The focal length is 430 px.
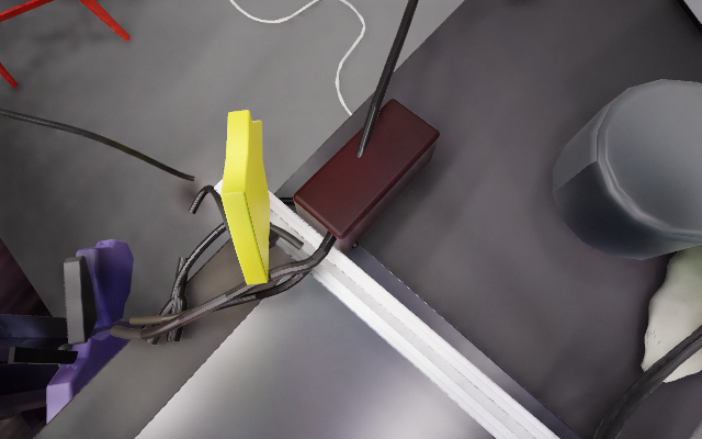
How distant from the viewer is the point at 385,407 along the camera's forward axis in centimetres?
29.5

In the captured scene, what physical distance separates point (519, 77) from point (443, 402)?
268 millimetres

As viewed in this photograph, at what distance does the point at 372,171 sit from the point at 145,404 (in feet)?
0.784

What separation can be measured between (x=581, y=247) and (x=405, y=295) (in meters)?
0.140

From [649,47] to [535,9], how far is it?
10.0 centimetres

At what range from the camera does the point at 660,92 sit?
0.273m

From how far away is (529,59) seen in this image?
1.206 ft

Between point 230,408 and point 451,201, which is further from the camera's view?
point 451,201

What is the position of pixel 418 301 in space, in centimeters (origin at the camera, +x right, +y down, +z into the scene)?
(4.9, 5.9, 31.1)

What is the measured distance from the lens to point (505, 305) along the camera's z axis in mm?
318

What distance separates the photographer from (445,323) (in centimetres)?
30.6

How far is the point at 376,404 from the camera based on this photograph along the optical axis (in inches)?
11.64

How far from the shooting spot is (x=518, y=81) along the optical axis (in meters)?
0.363

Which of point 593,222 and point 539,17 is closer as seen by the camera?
point 593,222

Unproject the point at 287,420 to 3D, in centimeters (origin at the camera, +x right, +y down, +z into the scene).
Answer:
(-4.4, 13.9, 29.7)

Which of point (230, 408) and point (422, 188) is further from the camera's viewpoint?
point (422, 188)

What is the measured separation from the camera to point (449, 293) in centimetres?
32.3
